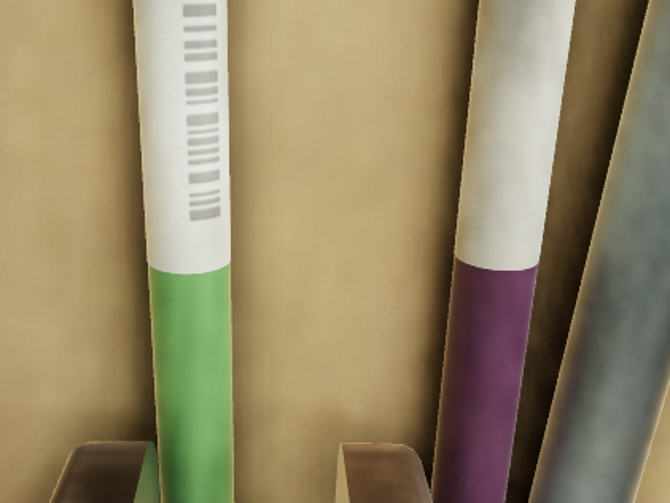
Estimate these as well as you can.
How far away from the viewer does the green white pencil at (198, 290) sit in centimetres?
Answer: about 7.0 cm
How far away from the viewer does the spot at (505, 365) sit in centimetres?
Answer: about 7.4 cm
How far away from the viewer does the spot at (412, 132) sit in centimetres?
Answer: about 7.4 cm
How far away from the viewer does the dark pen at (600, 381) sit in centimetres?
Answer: about 7.3 cm
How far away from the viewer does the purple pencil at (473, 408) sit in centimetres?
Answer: about 7.6 cm
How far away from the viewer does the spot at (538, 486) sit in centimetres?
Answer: about 8.0 cm
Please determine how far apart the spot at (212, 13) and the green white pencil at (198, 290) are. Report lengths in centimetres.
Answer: about 2.2 cm
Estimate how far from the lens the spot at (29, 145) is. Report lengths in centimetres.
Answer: about 7.2 cm
